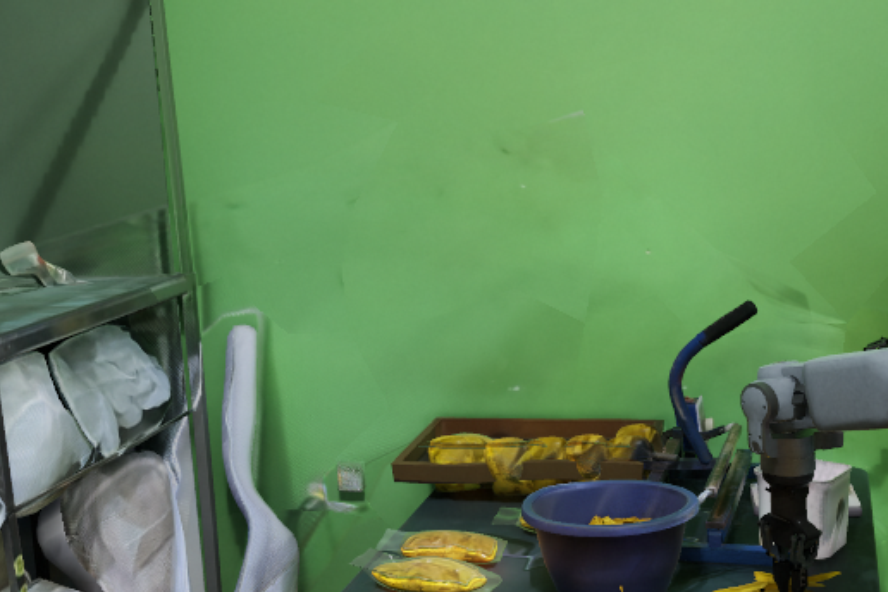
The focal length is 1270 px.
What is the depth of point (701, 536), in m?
2.172
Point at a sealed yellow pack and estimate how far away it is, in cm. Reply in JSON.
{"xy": [589, 463], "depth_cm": 230.5}
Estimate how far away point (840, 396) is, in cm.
161.8
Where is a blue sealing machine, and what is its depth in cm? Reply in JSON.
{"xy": [678, 450], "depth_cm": 243.3}
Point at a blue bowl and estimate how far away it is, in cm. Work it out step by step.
Pixel: (637, 548)
Edge pixels: (539, 544), (681, 544)
Size in pixels = 681 - 539 = 142 px
Physical size ≈ 21.1 cm
Distance = focal length · physical size / size in pixels = 1270 · 21.1 / 142 = 188.7 cm
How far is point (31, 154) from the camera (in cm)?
297.1
